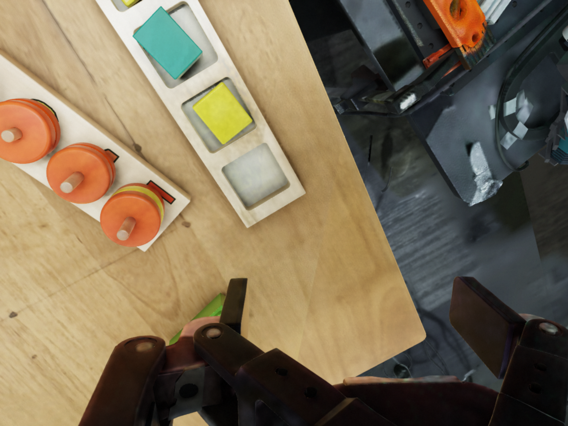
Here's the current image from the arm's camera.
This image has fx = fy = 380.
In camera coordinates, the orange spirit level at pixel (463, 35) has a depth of 15.1 in.
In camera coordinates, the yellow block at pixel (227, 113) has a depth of 10.1 in.
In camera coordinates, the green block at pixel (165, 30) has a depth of 8.6 in.
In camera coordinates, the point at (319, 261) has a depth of 13.1 in.
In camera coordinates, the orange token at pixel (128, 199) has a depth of 9.4 in.
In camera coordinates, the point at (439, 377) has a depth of 3.8 in.
